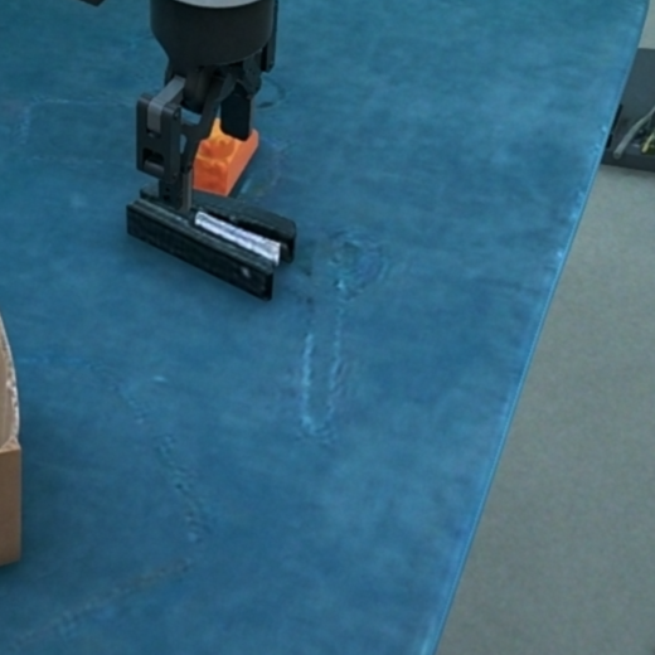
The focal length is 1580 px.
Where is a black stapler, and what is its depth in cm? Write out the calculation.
Location: (241, 233)
Opposite edges: (140, 192), (278, 260)
Size in pixels = sqrt((278 - 140)^2 + (260 - 192)^2) = 154 px
Actual size: about 10.8 cm
Depth = focal length * actual size / size in pixels = 1580 * 10.8 / 154 = 110.8 cm
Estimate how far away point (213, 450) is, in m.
0.99
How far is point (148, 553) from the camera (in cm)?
93.4
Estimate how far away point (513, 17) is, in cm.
131.5
